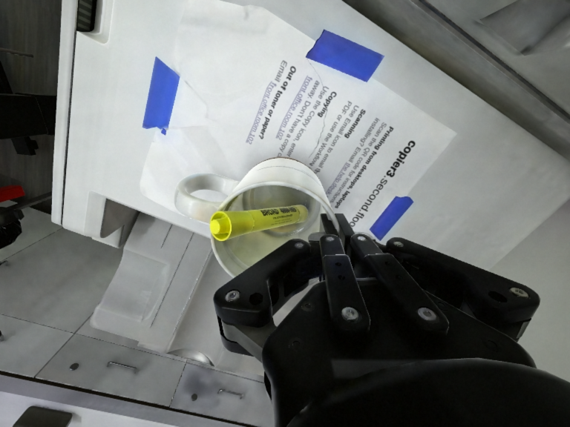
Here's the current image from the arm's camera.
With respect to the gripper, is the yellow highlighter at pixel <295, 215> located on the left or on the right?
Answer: Left.
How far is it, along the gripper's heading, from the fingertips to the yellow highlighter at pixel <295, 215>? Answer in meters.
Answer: Roughly 0.03 metres.
